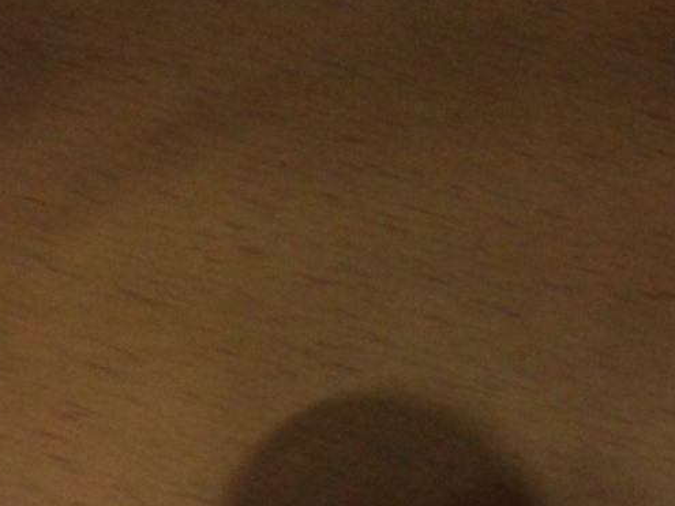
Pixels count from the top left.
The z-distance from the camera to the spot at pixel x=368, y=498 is 19.2 cm.
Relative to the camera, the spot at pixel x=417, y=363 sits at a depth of 19.6 cm.
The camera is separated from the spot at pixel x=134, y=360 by 19.6 cm.
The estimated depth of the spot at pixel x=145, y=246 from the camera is 19.9 cm.
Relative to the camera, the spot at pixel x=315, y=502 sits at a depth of 19.2 cm.
